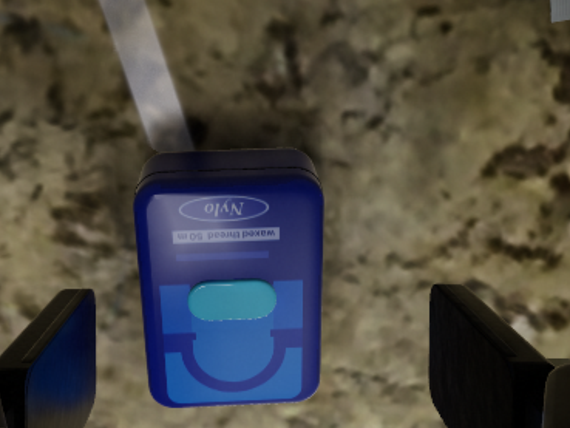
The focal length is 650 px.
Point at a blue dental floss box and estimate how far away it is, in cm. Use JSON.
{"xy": [241, 345], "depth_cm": 13.9}
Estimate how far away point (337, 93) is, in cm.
14.1
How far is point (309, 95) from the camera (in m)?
0.141
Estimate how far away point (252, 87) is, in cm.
14.0
